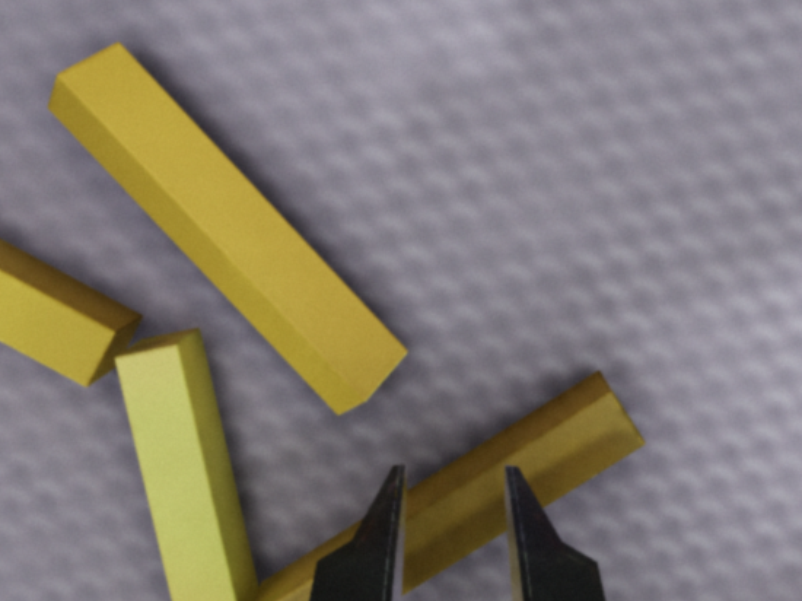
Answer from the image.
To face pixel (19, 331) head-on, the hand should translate four inches left and one inch up.
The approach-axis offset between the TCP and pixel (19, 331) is one inch.
